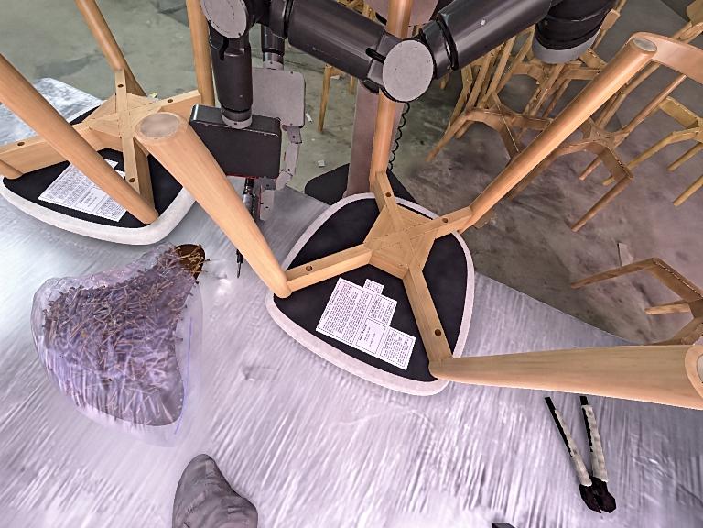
How far away does the light wood chair near (351, 291) sit from the point where this was shot? A rough figure will do. -> Maybe 24 inches.
Depth estimate for the long pale handled cutters near (594, 489), please. A rough figure will do. -> About 21 inches.
Estimate the camera's range to the surface at (550, 238). A rough figure will do. -> About 68 inches.
depth of the surface at (171, 100)
A rough figure will do. -> Its depth is about 29 inches.
